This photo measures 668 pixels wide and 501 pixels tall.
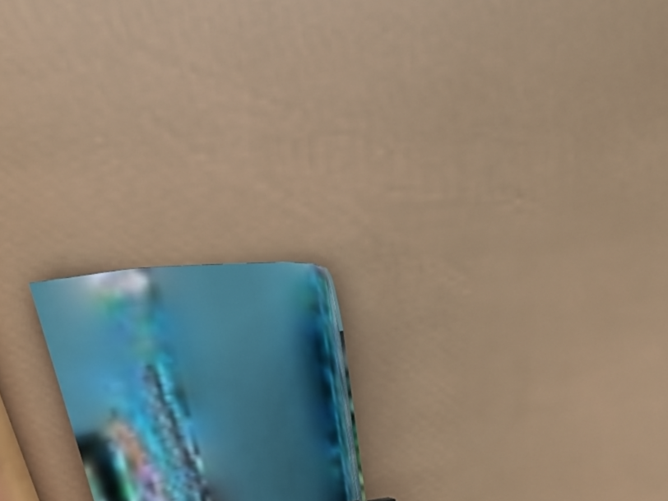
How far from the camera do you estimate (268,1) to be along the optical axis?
149 millimetres

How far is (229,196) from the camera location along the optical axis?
0.523 ft

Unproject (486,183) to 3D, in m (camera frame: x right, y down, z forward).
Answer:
(0.041, -0.018, 0.166)

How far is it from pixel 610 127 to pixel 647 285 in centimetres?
4.9

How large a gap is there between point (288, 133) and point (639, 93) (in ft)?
0.304

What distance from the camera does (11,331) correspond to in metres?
0.163

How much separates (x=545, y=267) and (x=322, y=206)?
66mm

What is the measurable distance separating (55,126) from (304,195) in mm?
64

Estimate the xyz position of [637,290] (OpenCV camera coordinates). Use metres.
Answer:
(0.089, 0.012, 0.179)

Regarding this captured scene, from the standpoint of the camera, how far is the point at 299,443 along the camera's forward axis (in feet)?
0.584

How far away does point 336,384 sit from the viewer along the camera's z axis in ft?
0.552

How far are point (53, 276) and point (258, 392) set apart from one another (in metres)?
0.065

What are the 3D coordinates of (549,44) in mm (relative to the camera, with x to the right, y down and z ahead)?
(54, -52, 158)

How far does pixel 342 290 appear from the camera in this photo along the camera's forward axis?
0.556ft

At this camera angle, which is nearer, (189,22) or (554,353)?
(189,22)

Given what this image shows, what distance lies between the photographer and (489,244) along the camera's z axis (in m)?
0.170

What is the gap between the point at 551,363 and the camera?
7.18 inches

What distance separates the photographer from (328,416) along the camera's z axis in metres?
0.174

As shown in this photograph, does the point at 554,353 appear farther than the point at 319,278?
Yes

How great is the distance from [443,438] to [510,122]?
0.315ft

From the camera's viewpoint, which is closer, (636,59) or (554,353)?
(636,59)
